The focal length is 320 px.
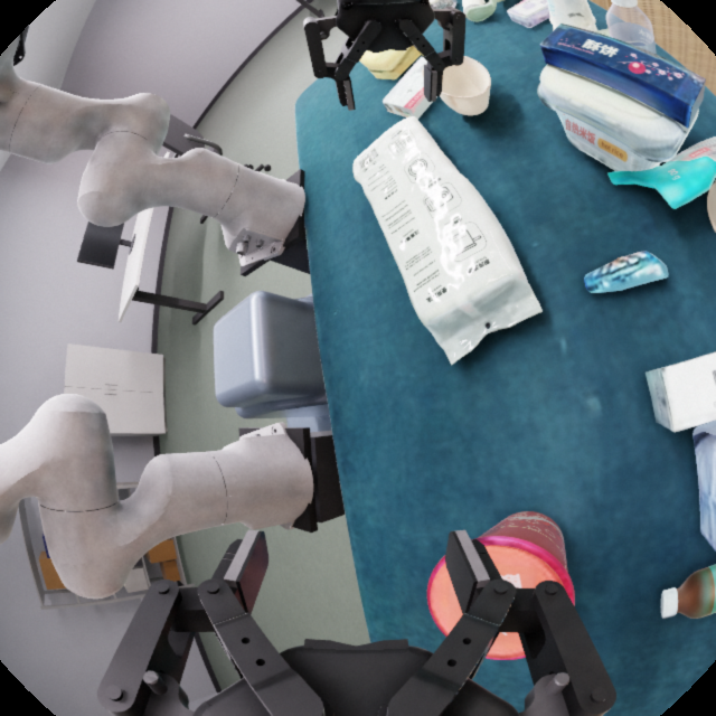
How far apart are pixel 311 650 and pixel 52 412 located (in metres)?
0.35

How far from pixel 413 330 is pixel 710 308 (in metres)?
0.34

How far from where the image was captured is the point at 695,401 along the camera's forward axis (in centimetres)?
13.8

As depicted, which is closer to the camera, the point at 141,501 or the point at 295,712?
the point at 295,712

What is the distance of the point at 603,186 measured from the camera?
0.24 metres

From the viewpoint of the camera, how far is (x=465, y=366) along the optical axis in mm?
341

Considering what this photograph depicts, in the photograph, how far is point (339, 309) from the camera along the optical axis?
1.554ft

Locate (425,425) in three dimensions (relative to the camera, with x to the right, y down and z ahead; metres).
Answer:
(0.079, 0.079, 0.366)

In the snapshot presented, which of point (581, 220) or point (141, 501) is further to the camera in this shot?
point (141, 501)

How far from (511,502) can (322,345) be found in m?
0.34

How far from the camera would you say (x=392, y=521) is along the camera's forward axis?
379 millimetres

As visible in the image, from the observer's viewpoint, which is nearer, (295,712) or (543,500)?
(295,712)

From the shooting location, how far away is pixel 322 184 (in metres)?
0.54

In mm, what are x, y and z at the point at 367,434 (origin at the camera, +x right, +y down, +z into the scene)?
(13, 101, 419)

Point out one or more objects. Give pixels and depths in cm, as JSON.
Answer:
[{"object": "small blue package", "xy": [631, 272], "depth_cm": 21.1}, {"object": "white plastic tub", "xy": [615, 149], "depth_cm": 20.0}, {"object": "long white package", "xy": [449, 276], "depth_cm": 29.3}, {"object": "dark blue long box", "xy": [558, 53], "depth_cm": 17.6}]

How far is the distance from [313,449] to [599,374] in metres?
0.40

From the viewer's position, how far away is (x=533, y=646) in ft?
0.23

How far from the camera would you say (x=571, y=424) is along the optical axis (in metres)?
0.26
